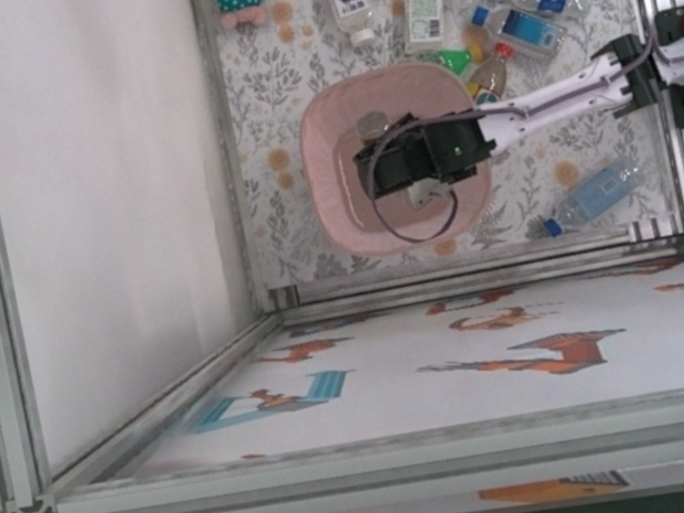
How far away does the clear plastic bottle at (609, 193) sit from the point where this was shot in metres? 1.292 metres, roughly.
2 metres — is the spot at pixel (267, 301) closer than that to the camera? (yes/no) Yes.
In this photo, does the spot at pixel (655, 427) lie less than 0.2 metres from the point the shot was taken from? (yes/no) No.
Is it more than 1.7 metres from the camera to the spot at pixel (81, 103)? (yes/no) No.
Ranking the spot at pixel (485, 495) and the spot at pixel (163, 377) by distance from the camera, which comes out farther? It's the spot at pixel (163, 377).
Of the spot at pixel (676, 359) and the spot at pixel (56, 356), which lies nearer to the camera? The spot at pixel (56, 356) is closer.
